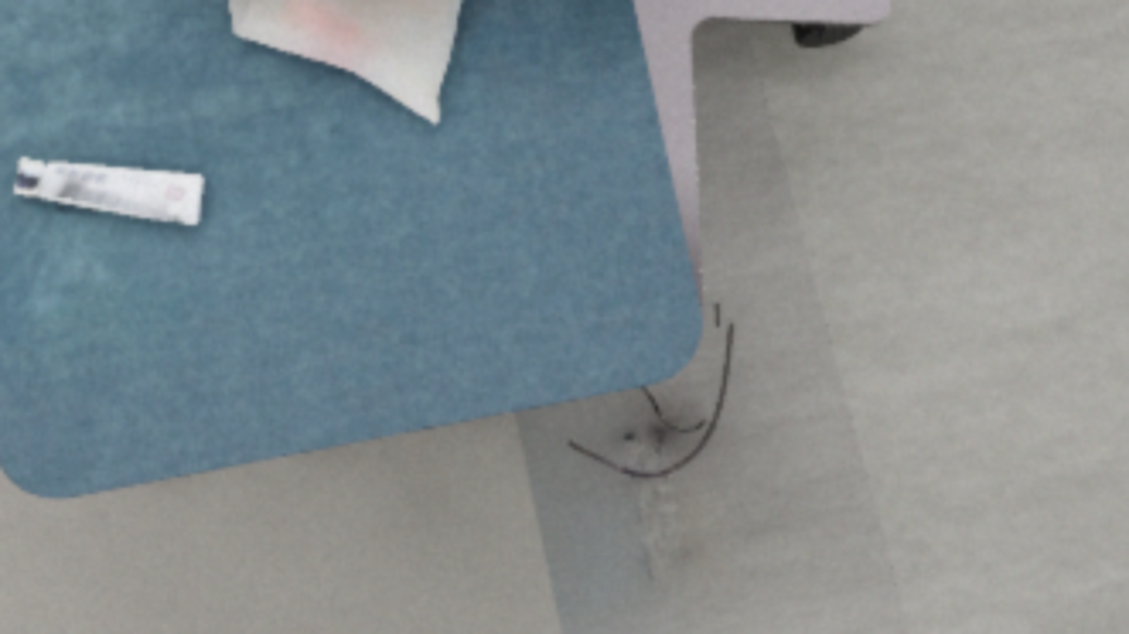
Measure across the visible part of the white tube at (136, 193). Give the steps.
Actual size ≈ 15.8 cm
Endpoints: (38, 183), (201, 200)
Size in the image = √((201 − 38)² + (200 − 183)²) = 164 px
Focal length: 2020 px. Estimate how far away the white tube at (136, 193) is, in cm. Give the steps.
Depth = focal length × actual size / size in the image = 2020 × 15.8 / 164 = 194.6 cm
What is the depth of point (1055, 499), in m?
2.72
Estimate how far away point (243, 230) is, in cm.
199.5
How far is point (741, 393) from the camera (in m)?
2.73
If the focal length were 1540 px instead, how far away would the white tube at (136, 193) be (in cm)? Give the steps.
Depth = focal length × actual size / size in the image = 1540 × 15.8 / 164 = 148.4 cm
